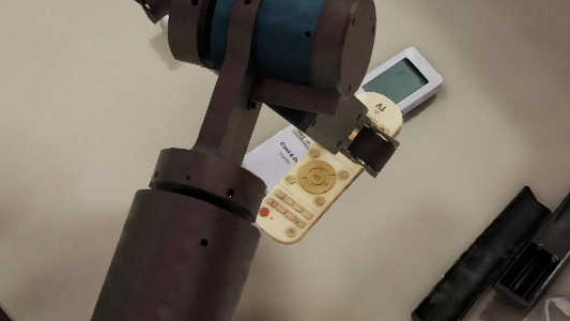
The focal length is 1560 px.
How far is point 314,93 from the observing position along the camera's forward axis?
2.759ft

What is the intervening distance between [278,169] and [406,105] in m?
0.128

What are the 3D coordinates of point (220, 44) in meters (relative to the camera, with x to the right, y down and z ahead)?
(-0.035, -0.063, 0.847)

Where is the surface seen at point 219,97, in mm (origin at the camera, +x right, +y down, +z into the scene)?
(-35, -33, 835)

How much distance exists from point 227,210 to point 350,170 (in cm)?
39.3

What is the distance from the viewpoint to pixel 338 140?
1.060 metres

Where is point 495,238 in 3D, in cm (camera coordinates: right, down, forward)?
(17.9, 6.6, 133.1)

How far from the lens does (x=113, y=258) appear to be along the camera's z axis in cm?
81.8

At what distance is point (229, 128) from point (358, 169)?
0.379m

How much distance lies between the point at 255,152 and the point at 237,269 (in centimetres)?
55.5

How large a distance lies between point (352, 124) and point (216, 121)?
0.246 m

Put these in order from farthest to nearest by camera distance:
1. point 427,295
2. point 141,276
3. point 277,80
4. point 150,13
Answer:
point 427,295 → point 150,13 → point 277,80 → point 141,276

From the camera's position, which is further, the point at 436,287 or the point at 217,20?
the point at 436,287

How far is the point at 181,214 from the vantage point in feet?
2.629

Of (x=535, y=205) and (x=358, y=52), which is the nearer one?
(x=358, y=52)

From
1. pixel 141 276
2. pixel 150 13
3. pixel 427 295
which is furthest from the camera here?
pixel 427 295

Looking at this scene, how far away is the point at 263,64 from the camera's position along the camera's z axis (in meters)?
0.843

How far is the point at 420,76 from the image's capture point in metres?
1.391

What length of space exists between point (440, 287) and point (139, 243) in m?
0.548

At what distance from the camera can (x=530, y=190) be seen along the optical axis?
1.340m

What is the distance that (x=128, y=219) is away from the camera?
0.821 m

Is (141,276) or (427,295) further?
(427,295)

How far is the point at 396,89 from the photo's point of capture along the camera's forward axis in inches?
54.56
